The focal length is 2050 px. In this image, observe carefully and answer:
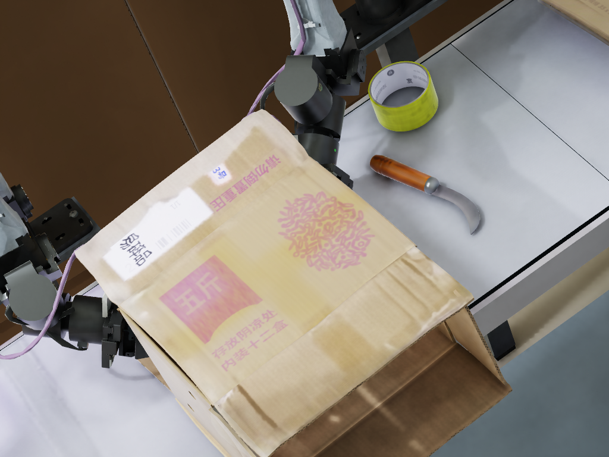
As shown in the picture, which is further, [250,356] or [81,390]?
[81,390]

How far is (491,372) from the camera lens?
240.8cm

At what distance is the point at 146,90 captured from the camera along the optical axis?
351.2 cm

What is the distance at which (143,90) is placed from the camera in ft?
11.513

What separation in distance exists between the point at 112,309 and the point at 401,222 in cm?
39.6

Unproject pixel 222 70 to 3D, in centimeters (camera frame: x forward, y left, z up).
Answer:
(357.2, 14.3, 27.5)

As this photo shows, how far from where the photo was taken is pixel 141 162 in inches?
142.00

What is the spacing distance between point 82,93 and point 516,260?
1164mm

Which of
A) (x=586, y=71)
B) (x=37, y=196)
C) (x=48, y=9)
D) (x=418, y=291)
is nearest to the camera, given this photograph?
(x=418, y=291)

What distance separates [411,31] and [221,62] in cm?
39.2

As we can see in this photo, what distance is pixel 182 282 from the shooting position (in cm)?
235.9

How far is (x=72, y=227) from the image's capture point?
2.718 metres

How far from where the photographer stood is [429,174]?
2.636 m

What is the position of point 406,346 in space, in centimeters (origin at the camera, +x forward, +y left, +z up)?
(222.1, -11.1, -12.8)

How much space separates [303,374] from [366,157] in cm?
52.6

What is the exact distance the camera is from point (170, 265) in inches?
93.74

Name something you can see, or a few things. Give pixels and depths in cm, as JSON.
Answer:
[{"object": "brown cardboard box", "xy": [279, 341], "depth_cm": 226.3}, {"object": "curved knife", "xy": [391, 171], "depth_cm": 262.9}, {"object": "yellow-green packing tape roll", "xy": [379, 89], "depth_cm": 272.3}]

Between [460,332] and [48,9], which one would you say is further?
[48,9]
